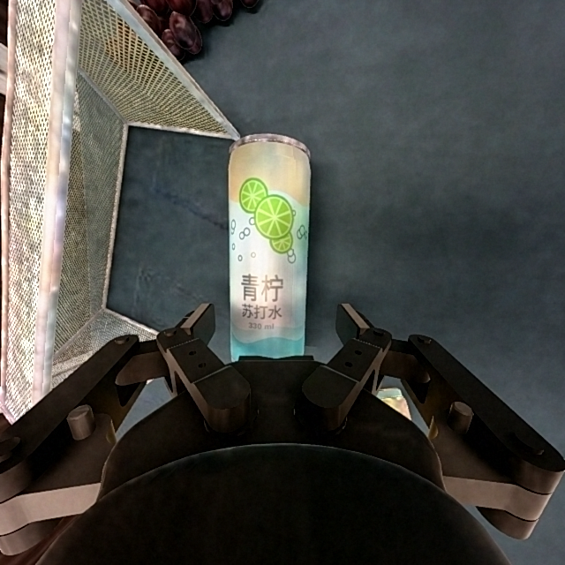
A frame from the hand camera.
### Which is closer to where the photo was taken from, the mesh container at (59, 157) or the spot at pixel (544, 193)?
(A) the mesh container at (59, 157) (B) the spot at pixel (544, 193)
A

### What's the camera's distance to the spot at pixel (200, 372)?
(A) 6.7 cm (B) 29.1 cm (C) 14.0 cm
A

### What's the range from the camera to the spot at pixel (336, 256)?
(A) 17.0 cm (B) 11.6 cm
A

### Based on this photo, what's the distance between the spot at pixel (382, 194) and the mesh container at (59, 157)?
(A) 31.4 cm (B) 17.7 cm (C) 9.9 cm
B

